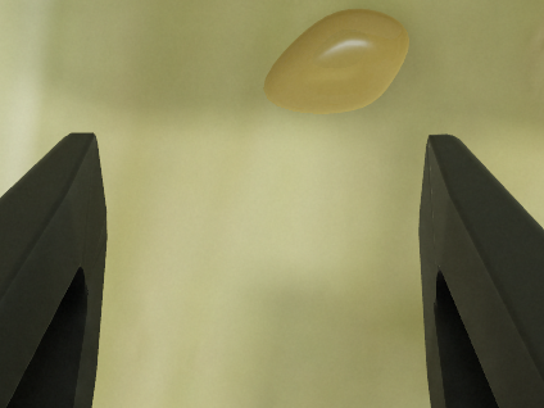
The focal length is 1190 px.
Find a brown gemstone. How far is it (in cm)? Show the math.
Location: (352, 76)
Edges: (294, 111), (390, 16)
Size in pixels = sqrt((390 - 294)^2 + (111 - 16)^2) = 135 px
Actual size: about 1.9 cm
Distance from the camera = focal length * actual size / size in pixels = 1190 * 1.9 / 135 = 16.7 cm
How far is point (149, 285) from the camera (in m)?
0.197
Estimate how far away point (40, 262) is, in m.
0.100
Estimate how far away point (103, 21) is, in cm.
16.6
